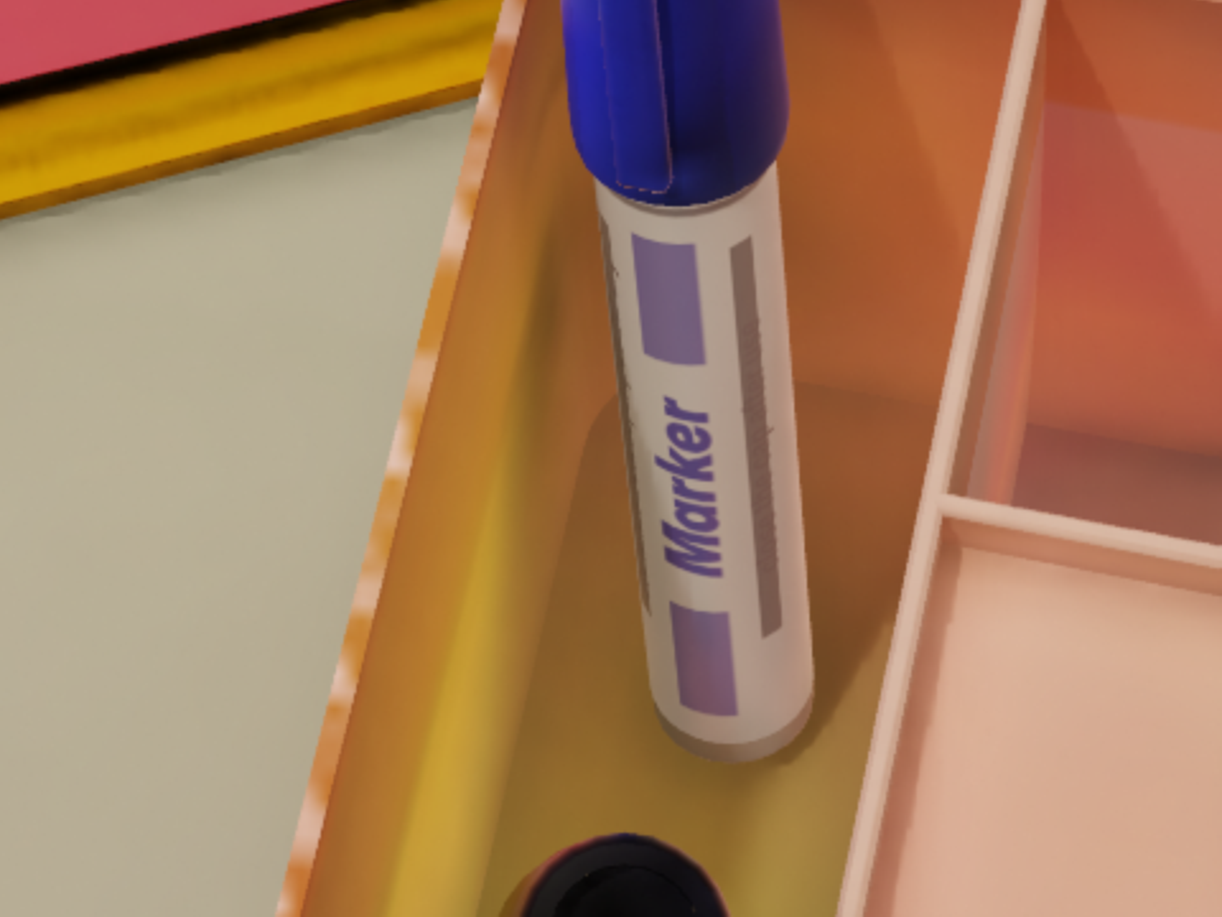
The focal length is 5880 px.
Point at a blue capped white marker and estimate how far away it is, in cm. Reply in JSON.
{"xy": [681, 327], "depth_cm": 47.9}
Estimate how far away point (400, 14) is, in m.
0.562
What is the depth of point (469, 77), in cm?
55.9
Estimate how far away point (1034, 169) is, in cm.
48.4
